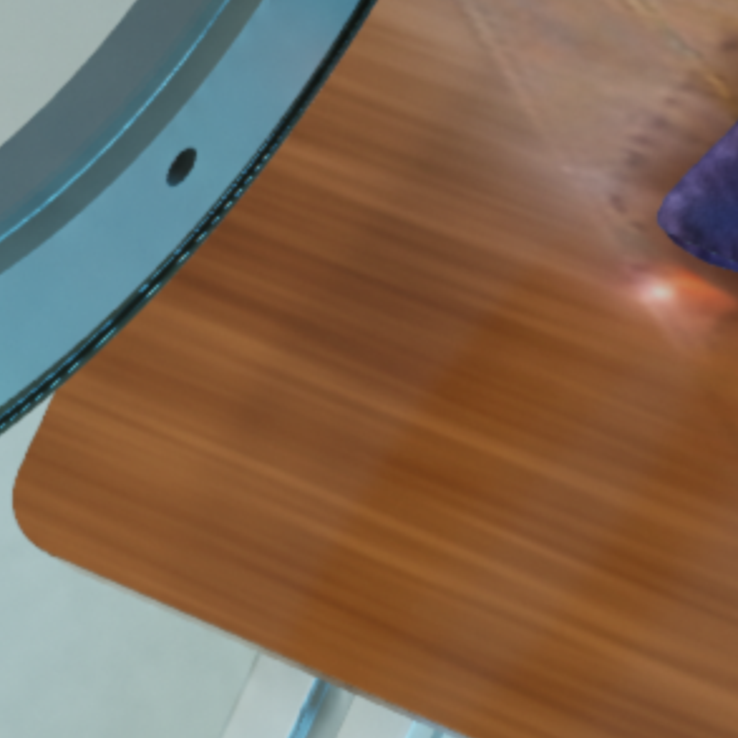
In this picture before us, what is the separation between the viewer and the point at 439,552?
52.6 cm

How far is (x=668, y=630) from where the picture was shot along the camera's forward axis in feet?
1.676

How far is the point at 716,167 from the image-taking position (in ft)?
1.709

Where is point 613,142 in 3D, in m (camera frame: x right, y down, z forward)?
(0.049, -0.046, 0.542)

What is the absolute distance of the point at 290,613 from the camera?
0.530m

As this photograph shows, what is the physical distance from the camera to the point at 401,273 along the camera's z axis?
0.545 m

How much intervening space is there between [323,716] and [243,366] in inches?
2.92

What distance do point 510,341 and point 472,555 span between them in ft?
0.144

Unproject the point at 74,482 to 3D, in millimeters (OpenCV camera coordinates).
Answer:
(-60, 23, 548)

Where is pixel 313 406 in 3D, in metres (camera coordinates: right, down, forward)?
(-0.011, 0.008, 0.541)

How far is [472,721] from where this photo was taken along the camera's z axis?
0.515 meters

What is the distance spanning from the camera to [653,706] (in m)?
0.507

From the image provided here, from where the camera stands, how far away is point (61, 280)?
41.2cm

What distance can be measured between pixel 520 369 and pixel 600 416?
1.9 cm

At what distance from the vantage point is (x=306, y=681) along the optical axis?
545mm

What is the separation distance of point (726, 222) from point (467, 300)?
0.056 metres

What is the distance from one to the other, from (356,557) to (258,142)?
11.7 cm
